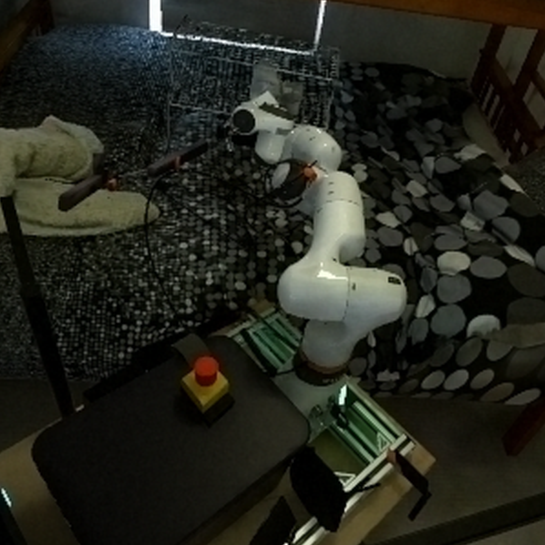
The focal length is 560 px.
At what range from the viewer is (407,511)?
6.455ft

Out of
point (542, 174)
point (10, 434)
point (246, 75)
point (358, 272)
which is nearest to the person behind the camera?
point (358, 272)

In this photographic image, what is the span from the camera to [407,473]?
1.197 metres

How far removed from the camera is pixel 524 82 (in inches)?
92.23

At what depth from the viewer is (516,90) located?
7.627 feet

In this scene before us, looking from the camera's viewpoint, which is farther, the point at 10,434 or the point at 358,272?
the point at 10,434

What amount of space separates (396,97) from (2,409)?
6.492ft

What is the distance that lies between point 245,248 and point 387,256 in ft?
1.432

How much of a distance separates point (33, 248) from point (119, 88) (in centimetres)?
90.5

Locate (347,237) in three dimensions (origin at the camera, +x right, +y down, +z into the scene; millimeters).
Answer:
(152, -71, 1110)

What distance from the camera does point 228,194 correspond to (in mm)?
1812

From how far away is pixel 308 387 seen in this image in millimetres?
1217

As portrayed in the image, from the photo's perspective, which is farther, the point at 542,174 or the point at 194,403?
the point at 542,174

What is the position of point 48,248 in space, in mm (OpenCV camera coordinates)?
(-623, -69, 1601)

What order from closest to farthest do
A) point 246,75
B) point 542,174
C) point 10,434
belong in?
1. point 542,174
2. point 10,434
3. point 246,75

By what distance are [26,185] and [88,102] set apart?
544mm

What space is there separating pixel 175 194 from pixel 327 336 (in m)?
0.867

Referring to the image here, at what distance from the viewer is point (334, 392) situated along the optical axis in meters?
1.241

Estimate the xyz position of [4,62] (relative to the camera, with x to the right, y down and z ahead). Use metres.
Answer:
(-0.993, -0.783, 2.108)

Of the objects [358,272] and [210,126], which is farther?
[210,126]

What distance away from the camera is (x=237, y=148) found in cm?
201.9

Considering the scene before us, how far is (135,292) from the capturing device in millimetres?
1590

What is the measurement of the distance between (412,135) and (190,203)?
0.920m
